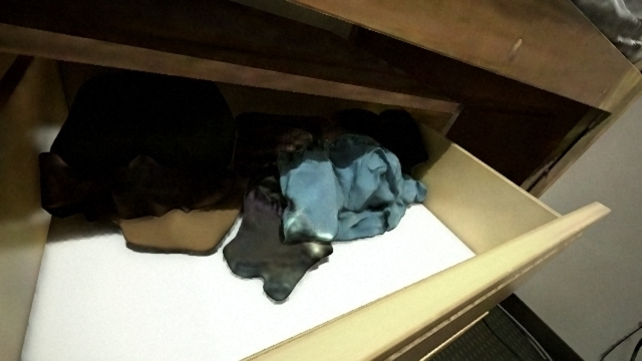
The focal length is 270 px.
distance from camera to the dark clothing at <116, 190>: 28 cm.
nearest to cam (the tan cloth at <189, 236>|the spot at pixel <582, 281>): The tan cloth at <189, 236>.
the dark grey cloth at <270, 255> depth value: 33 cm.
